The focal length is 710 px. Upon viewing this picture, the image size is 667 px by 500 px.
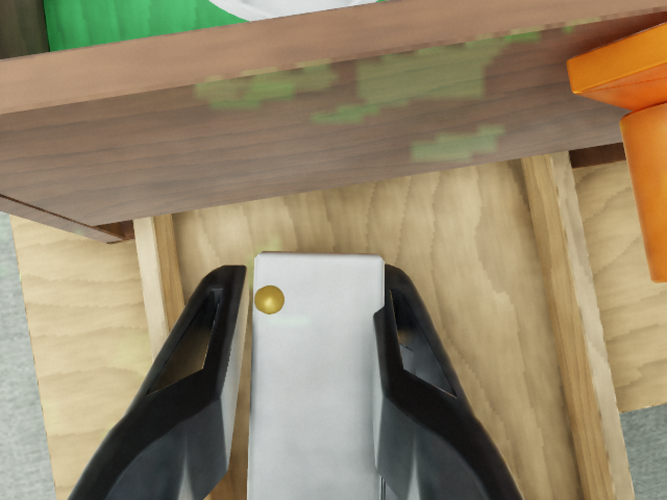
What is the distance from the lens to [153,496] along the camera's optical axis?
66 millimetres

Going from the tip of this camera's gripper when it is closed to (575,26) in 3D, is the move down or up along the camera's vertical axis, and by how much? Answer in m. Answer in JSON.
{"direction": "up", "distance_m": 0.017}

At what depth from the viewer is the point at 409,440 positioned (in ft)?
0.24

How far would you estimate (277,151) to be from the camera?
0.08 meters

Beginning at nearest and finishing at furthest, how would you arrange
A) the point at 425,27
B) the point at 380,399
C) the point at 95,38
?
the point at 425,27, the point at 380,399, the point at 95,38

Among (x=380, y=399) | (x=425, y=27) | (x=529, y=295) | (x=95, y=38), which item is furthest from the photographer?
(x=529, y=295)

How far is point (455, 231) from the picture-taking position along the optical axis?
4.75 inches

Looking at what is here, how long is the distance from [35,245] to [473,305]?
7.8 cm

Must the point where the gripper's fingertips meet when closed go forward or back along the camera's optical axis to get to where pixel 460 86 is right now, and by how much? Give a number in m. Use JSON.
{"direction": "back", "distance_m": 0.033}

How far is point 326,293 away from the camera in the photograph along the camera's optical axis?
86 mm

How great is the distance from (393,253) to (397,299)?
0.03 m

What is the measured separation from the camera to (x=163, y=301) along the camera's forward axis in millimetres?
105

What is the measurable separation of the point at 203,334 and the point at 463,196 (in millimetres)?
53

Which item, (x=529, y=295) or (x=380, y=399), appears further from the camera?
(x=529, y=295)

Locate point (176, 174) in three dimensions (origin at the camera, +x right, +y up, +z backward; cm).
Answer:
(-1.8, 0.8, -8.0)

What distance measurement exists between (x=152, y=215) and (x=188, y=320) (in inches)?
0.94

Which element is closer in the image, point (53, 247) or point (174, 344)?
point (174, 344)

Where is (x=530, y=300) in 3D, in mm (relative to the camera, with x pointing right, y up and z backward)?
(33, -8, -120)

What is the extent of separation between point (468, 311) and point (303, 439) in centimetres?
4.5

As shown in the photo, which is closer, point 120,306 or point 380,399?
point 380,399

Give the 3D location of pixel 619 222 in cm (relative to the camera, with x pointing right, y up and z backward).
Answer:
(5.2, 0.5, -12.9)

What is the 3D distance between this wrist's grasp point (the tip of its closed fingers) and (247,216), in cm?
2.8

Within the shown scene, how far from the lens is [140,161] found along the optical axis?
0.07 meters

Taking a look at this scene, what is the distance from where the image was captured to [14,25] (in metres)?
0.09

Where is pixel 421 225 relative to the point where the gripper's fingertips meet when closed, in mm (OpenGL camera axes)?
(17, 5, -24)

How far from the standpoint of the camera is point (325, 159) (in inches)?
3.33
